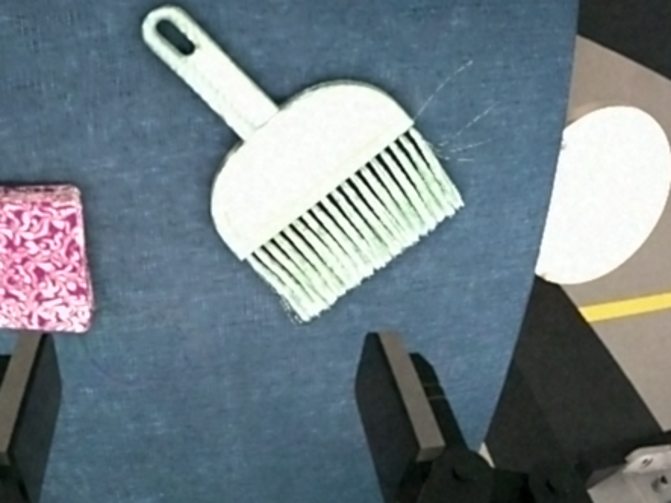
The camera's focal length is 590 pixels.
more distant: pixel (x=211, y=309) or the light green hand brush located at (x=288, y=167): Pixel (x=211, y=309).
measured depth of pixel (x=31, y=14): 24.0 centimeters.
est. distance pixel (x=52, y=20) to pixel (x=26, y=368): 20.5 centimeters.
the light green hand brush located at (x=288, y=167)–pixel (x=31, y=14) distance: 15.1 centimeters.
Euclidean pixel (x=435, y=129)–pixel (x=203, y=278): 15.7 centimeters.
